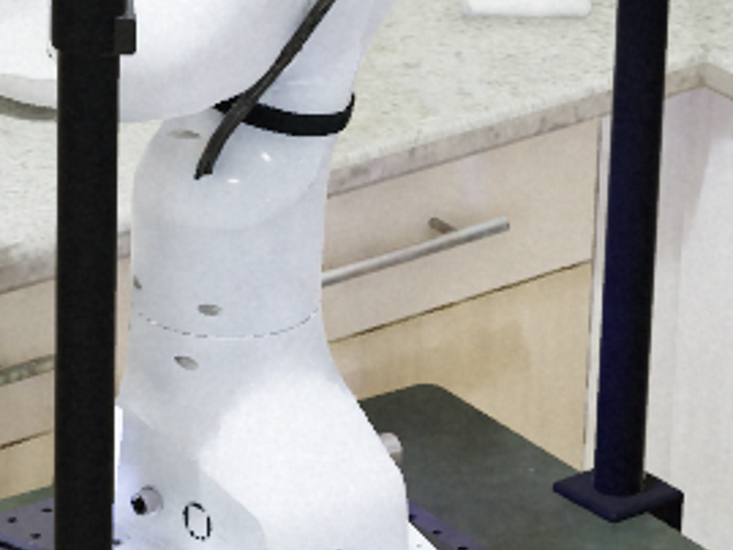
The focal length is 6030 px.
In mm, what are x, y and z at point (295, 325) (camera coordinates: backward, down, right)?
(-3448, 29, -40)

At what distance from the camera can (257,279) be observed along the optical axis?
3419 millimetres

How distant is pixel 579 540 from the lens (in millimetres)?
3662

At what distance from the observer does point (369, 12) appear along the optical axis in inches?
134.50

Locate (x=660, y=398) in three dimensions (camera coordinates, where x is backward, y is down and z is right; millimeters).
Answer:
(-4284, 88, 209)

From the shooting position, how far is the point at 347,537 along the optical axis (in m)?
3.427

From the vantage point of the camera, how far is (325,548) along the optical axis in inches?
134.69

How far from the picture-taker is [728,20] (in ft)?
13.695

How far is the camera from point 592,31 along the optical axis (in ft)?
13.614

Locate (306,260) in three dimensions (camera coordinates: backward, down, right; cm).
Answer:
(-343.8, -0.9, -3.4)

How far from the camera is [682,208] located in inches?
166.48

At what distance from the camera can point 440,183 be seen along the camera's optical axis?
4.069 metres
